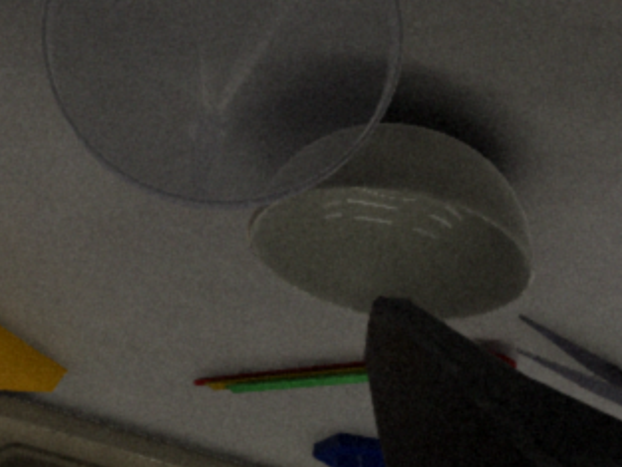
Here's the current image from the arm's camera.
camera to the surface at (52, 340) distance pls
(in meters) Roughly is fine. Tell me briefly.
The estimated depth of the surface at (52, 340) from the camera is 0.41 meters.
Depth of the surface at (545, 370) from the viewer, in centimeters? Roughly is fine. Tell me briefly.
The estimated depth of the surface at (545, 370) from the camera is 34 centimeters.
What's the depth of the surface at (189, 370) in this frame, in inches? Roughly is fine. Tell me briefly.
The distance from the camera to the surface at (189, 370) is 16 inches.
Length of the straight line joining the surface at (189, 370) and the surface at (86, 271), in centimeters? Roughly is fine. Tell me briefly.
The real-world distance between the surface at (189, 370) and the surface at (86, 271) is approximately 9 centimeters.
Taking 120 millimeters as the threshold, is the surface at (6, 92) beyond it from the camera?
yes
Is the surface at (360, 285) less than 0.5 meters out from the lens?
yes
